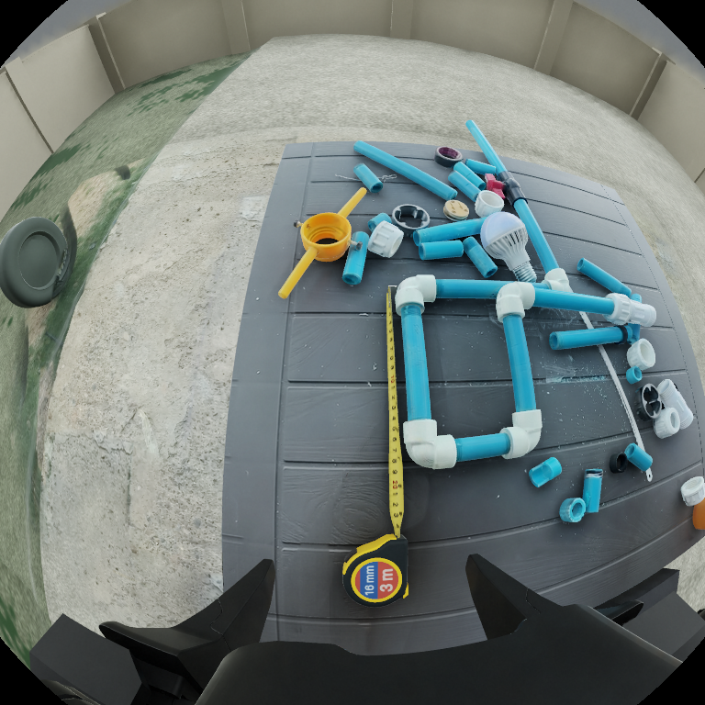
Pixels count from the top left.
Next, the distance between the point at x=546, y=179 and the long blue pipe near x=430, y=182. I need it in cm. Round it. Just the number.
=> 28
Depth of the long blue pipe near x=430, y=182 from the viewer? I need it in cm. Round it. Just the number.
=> 41
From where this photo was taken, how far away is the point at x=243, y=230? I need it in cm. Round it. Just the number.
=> 130
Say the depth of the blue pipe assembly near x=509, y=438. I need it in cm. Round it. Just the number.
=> 26
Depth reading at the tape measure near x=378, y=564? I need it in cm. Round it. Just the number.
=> 21
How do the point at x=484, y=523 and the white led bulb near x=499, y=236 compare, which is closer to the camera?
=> point at x=484, y=523
